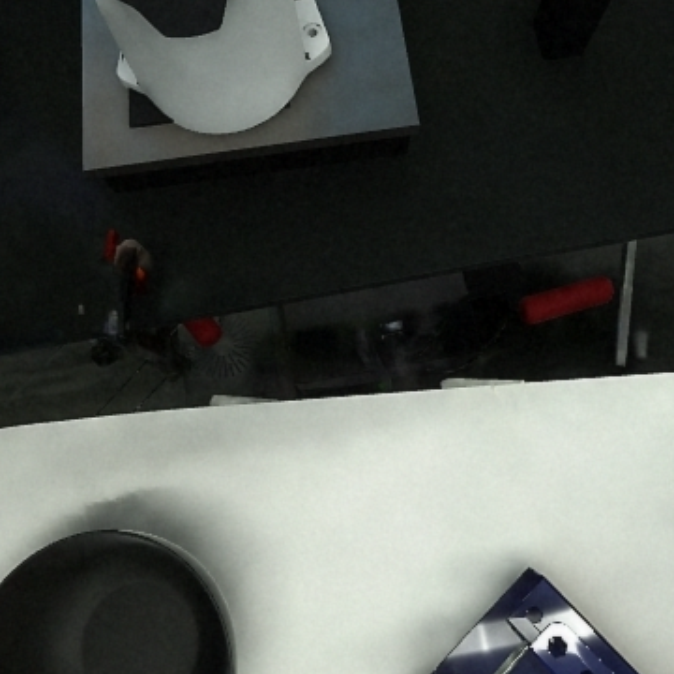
- excess range of the surface at (326, 79) relative to the surface at (461, 540) (meters): 0.074
- Euclidean the surface at (433, 641)–the surface at (205, 122) (meters): 0.438
- range the surface at (422, 609) to the surface at (540, 201) (meters): 0.353
- lens-to-surface at (433, 641) distance (meters): 0.341
